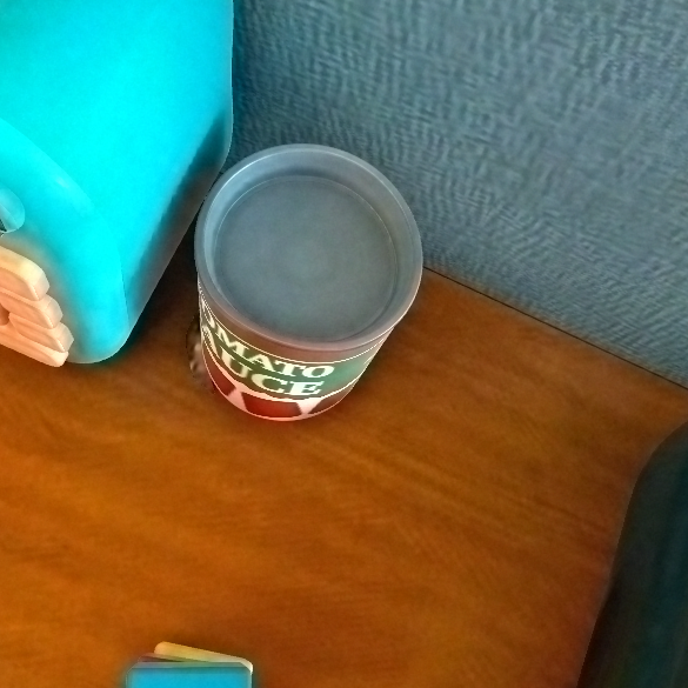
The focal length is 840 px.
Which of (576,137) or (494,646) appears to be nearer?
(576,137)

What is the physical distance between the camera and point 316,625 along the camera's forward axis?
0.964 feet

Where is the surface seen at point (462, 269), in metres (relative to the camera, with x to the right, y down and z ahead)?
(0.047, -0.030, 0.346)

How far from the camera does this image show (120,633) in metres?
0.281

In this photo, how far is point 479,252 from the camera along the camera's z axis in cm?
32.9

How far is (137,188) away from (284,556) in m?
0.149

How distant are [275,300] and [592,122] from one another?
0.339 feet

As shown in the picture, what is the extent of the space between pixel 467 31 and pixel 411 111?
4.1cm

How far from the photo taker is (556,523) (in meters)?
0.322

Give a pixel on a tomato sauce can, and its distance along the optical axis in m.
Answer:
[319,253], 0.262 m

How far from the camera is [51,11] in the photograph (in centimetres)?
18.3

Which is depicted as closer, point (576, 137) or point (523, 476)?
point (576, 137)

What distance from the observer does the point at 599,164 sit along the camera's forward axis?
0.854 ft

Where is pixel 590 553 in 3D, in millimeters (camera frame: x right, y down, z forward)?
(92, 79, 321)

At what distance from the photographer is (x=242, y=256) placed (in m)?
0.257

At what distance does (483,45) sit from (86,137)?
4.44 inches

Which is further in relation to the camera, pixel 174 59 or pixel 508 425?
pixel 508 425

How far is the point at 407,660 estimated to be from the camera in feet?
0.971
